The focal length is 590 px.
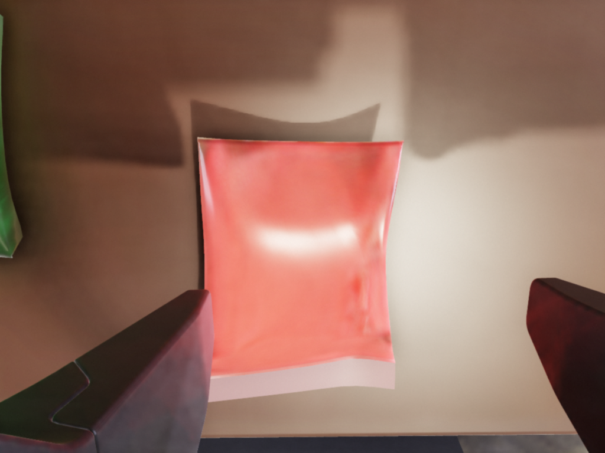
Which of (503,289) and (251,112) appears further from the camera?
(503,289)

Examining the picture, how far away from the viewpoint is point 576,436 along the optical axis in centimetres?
40.2

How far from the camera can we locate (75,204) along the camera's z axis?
15.1 cm

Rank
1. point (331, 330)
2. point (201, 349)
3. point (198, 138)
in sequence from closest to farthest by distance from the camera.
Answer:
point (201, 349), point (198, 138), point (331, 330)

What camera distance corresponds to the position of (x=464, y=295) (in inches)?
6.48

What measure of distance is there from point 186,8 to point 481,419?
14.4 centimetres

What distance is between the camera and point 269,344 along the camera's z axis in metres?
0.152

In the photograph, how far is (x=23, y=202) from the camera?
15.0cm

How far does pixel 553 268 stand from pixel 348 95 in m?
0.075

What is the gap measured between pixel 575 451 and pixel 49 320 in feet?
1.199

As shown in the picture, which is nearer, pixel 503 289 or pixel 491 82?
pixel 491 82

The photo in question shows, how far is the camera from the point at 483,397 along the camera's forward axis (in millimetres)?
177

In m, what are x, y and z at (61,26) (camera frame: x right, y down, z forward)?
(-0.055, -0.046, 0.135)

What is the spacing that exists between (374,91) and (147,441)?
0.329ft

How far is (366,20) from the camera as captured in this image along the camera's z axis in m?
0.137

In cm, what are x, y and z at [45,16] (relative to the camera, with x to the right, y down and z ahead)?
(-5.9, -4.8, 13.4)

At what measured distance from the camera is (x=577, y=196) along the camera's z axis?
15.5 cm
